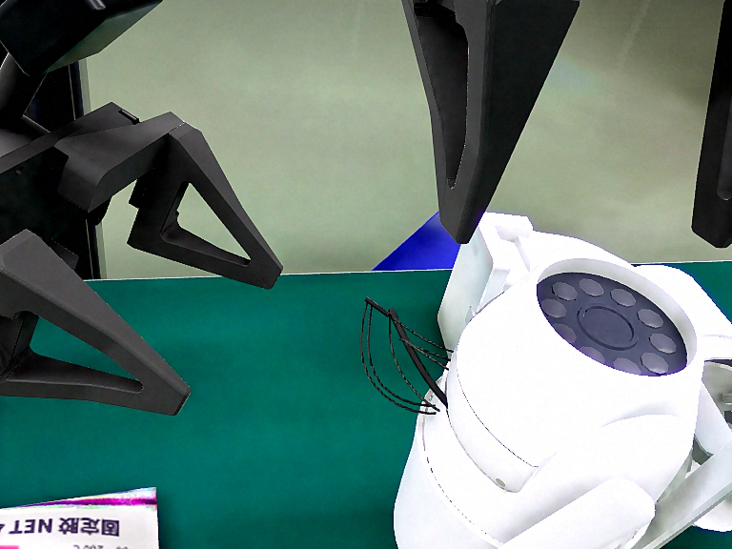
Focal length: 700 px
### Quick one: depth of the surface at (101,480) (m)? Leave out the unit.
0.371

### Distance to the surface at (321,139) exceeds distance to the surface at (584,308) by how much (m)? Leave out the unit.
1.877

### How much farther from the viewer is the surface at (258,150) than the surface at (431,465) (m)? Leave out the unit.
1.747

